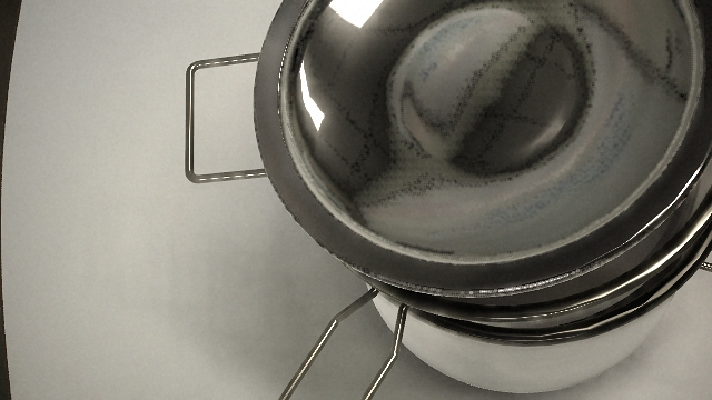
Prompt: distance from the surface at (577,265) to the metal cooking pot near (227,59)? Tell me briefly.
Response: Roughly 91 mm.

Prompt: Of the surface at (348,375) and the metal cooking pot near (227,59), which is a longer way from the camera? Tell me briefly.
Response: Probably the surface at (348,375).

Prompt: Out of the surface at (577,265) and the surface at (337,333), which is closer in? Tell me briefly.
Response: Looks like the surface at (577,265).

Prompt: Give me the range from the camera to the surface at (698,397). Answer in a sentence.
Response: Its depth is about 283 mm.

Prompt: depth of the surface at (330,363)
Tell me briefly.
Response: Around 299 mm.

Prompt: Straight-line distance, the surface at (200,369) to the surface at (348,375)? Answer in a sentence.
Response: The distance is about 42 mm.

Prompt: distance camera the surface at (319,249)
Tell me briefly.
Response: Close to 313 mm.

Prompt: I want to know how far the surface at (200,369) is from the camera. Answer in a sentence.
Response: The surface at (200,369) sits about 304 mm away.

